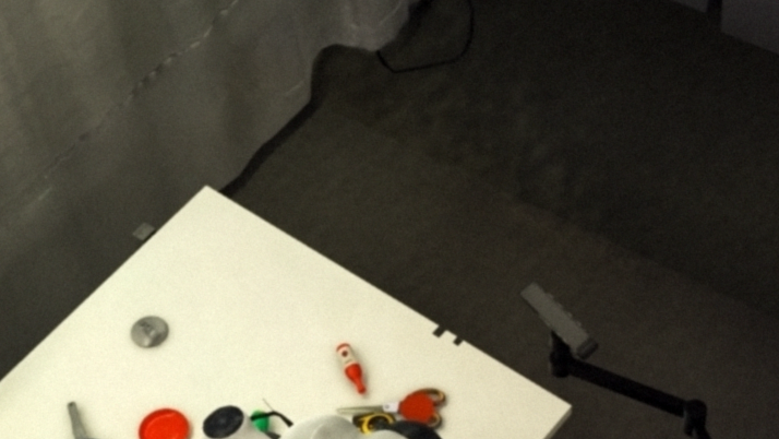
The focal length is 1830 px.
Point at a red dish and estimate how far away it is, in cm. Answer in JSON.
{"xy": [160, 427], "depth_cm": 342.3}
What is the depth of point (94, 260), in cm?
444.0
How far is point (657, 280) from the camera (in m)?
4.442
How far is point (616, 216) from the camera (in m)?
4.574
